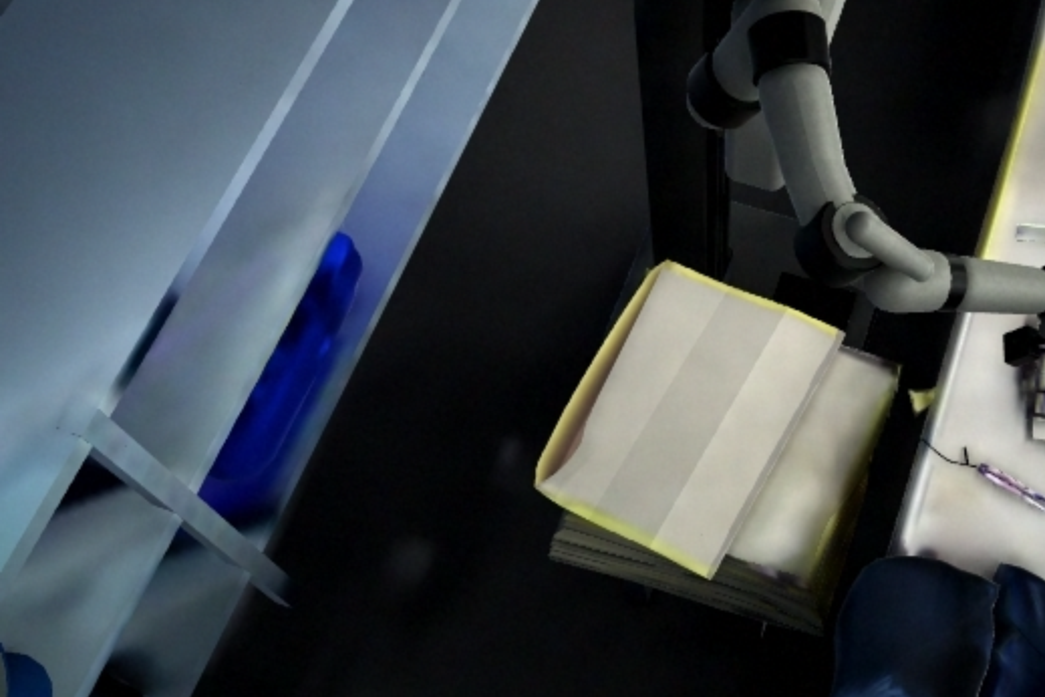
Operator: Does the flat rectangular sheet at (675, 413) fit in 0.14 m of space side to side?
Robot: no
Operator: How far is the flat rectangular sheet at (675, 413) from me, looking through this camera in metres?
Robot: 1.83 m
